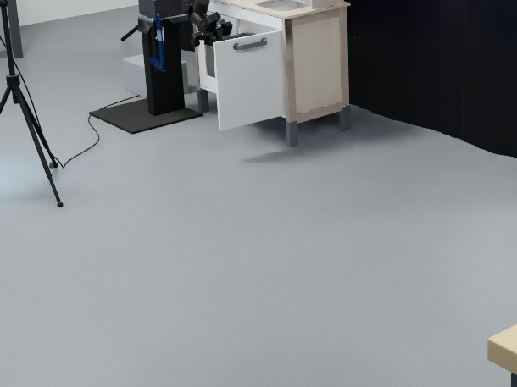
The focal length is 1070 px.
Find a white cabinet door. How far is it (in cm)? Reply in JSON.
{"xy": [252, 93], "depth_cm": 430.5}
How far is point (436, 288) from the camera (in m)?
3.231
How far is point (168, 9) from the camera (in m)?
4.689
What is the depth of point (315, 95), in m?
4.487
